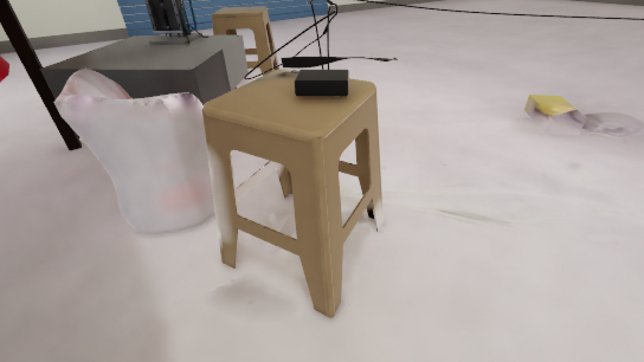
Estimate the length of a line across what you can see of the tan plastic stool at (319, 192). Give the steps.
Physical size ≈ 43.1 cm
Opposite edges: (213, 198), (380, 189)
Apparent size = sqrt((380 - 213)^2 + (198 - 189)^2) = 167 px
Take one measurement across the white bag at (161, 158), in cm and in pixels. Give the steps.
Physical size ≈ 49.8 cm
Opposite edges: (113, 80), (201, 223)
Apparent size = sqrt((201 - 113)^2 + (223 - 80)^2) = 168 px
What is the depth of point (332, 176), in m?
0.589
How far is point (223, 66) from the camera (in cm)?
130.4
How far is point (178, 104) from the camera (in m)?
0.766
